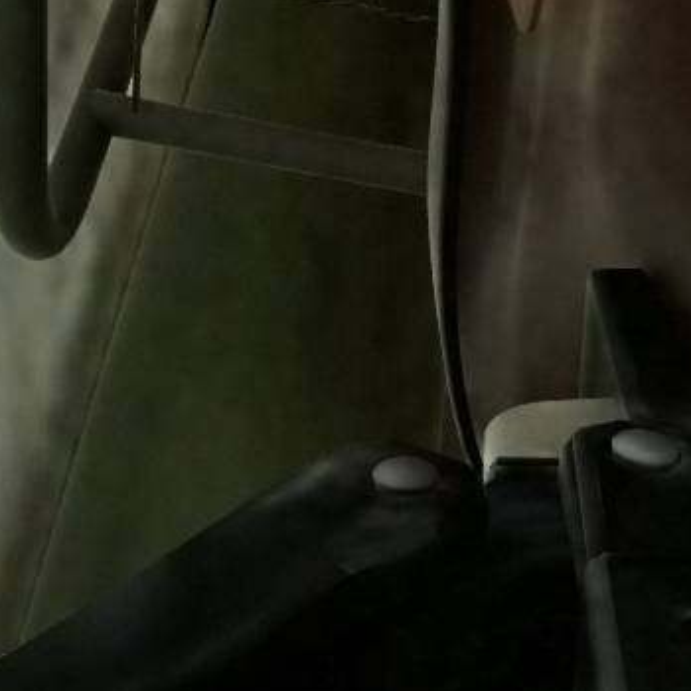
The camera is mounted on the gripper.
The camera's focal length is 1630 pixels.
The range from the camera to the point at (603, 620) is 9.9 cm.
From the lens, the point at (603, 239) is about 18.8 cm away.
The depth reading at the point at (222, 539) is 11.4 cm.
